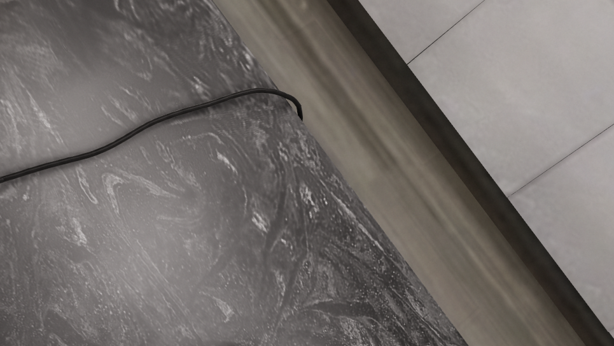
- How much is the distance from the spot at (234,195) to the black cord @ (196,107), in m?
- Approx. 0.12 m
- Give the depth of the black cord @ (196,107) relative to the camera. I need it in m.
- Approx. 2.05 m
- dist the spot at (127,141) to the spot at (166,27), in m?
- Approx. 0.21 m
- how far apart the spot at (121,322) and the spot at (126,25)
I need it in m.
- Approx. 0.43 m
